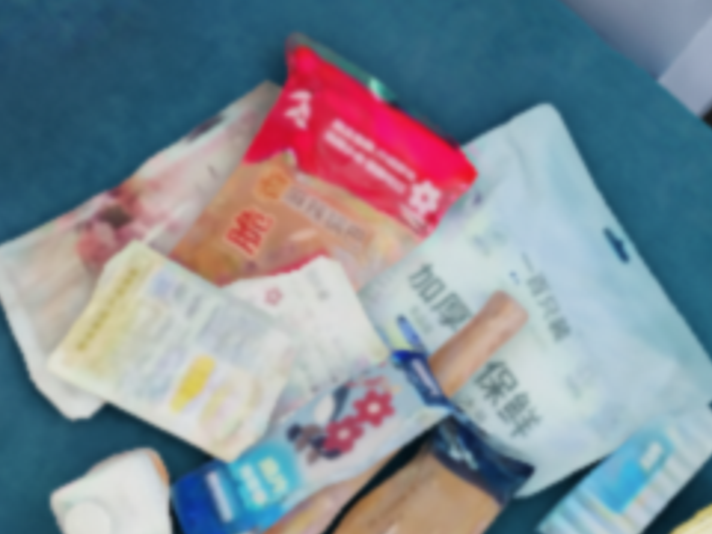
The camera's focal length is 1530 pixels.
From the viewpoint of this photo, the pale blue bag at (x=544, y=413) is 101 cm away.
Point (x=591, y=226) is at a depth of 104 cm.
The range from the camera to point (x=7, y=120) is 102 cm.
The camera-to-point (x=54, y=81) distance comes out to 103 cm.
